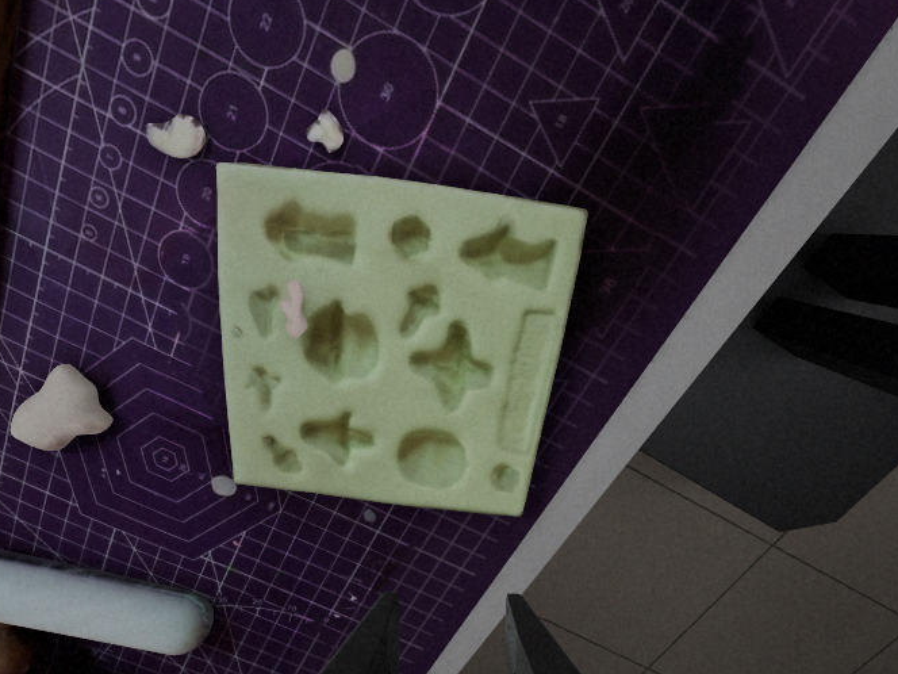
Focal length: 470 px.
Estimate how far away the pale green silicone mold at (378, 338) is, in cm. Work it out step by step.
Physical size ≈ 11.2 cm
Edge pixels: (220, 318), (556, 362)
Apparent size = sqrt((556 - 220)^2 + (362 - 318)^2) = 339 px
Distance from the camera = focal length * physical size / apparent size = 470 * 11.2 / 339 = 15.5 cm
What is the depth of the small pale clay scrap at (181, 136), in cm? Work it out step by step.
Physical size ≈ 1.8 cm
Edge pixels: (151, 145), (204, 130)
Apparent size = sqrt((204 - 151)^2 + (145 - 130)^2) = 55 px
Distance from the camera = focal length * physical size / apparent size = 470 * 1.8 / 55 = 15.4 cm
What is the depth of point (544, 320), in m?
0.15
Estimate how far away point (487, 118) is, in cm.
14.5
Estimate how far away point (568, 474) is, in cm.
18.9
